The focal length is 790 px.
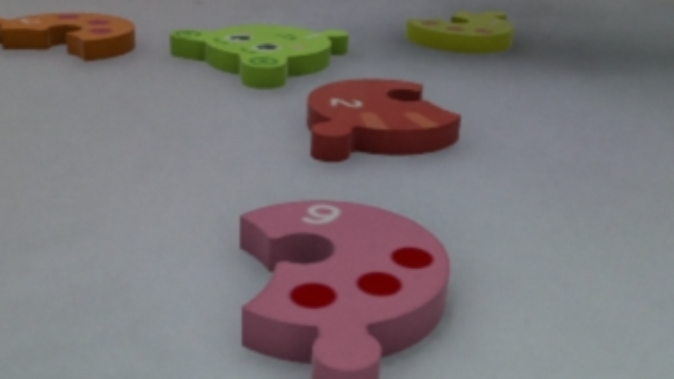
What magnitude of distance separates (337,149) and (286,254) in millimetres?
59

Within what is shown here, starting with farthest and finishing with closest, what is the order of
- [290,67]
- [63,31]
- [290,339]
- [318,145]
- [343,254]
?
[63,31], [290,67], [318,145], [343,254], [290,339]

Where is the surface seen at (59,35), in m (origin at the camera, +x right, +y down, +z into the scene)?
(-0.109, -0.061, 0.314)

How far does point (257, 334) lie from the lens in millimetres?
140

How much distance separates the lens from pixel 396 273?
0.499ft

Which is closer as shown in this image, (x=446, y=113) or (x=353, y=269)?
(x=353, y=269)

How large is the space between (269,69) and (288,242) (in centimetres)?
12.2

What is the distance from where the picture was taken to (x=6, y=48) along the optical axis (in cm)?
30.4

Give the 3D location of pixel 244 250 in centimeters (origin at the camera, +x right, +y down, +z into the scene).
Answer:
(-2.0, 1.3, 17.3)

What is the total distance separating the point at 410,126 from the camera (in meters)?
0.226

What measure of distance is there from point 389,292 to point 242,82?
0.152 m

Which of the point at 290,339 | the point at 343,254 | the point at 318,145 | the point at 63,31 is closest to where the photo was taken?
the point at 290,339

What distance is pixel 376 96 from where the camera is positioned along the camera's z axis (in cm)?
25.1

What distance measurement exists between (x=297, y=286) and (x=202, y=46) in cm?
17.7

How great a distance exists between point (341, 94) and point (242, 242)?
0.091 metres

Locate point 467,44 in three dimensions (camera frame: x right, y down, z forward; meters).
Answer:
(0.056, -0.062, 0.334)

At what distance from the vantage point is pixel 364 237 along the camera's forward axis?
165 mm

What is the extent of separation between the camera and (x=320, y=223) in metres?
0.169

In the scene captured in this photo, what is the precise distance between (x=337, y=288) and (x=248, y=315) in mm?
18

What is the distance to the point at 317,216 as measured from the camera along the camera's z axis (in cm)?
17.3

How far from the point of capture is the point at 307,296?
0.472 ft

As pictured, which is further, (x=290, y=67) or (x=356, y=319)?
(x=290, y=67)

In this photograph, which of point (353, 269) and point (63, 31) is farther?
point (63, 31)
